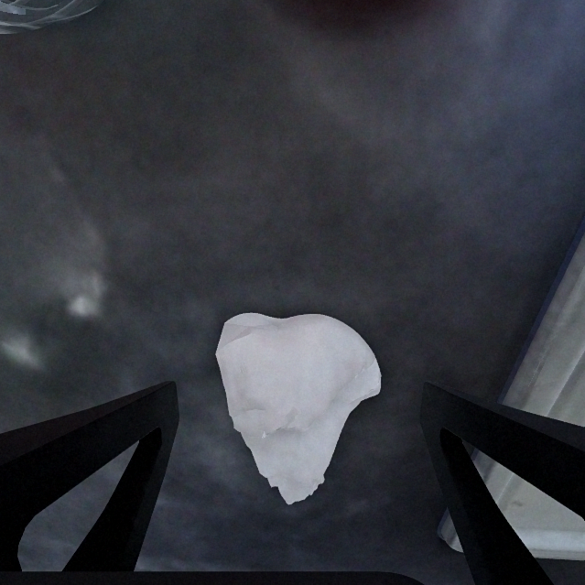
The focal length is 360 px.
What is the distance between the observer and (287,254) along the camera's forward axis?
0.106m

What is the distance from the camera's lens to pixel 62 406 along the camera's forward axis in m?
0.138

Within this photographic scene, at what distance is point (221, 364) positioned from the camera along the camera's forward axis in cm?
10.1

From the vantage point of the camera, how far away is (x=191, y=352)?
124 mm

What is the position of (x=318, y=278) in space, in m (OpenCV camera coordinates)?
(0.008, -0.004, 0.109)

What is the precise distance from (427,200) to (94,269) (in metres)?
0.099

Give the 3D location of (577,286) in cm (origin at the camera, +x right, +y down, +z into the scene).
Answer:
(8.0, -0.2, 10.2)

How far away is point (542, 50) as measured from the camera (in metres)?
0.081

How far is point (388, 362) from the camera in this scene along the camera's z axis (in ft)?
0.408

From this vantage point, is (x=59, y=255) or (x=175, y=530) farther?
(x=175, y=530)

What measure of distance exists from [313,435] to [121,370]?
7.1 cm

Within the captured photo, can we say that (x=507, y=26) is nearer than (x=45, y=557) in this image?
Yes

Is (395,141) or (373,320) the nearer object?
(395,141)

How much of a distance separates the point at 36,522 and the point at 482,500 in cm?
20.4

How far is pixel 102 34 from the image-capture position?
81 millimetres

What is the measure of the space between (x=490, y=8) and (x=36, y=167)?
115 millimetres

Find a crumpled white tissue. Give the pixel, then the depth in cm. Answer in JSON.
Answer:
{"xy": [275, 408], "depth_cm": 9.7}

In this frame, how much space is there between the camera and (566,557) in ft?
0.557
